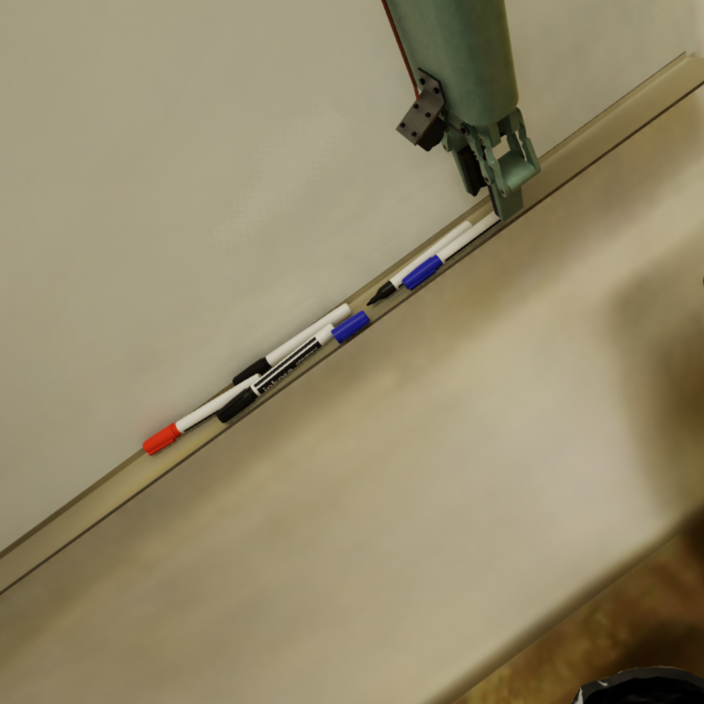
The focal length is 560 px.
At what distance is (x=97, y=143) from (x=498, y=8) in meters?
0.31

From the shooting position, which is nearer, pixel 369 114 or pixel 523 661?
pixel 369 114

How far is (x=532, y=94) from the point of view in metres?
0.52

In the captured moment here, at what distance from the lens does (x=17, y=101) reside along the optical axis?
0.41 m

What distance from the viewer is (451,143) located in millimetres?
457

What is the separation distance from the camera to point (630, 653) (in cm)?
94.2

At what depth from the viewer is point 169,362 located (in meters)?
0.54

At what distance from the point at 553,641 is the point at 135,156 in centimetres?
103.8

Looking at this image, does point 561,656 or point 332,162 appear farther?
point 561,656

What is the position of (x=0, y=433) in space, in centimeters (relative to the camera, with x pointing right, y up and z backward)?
(-32.0, -7.3, -52.4)

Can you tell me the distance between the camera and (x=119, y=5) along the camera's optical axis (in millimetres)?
397

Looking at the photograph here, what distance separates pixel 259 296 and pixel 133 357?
0.424 ft

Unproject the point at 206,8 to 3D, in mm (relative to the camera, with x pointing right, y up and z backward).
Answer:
(-109, 259, -413)

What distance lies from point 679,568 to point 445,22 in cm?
102.9

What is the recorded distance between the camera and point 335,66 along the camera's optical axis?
45.8 centimetres

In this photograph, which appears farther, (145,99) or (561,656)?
(561,656)

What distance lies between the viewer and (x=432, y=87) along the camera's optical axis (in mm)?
380

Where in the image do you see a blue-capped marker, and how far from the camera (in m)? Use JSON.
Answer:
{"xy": [413, 281], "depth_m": 0.519}
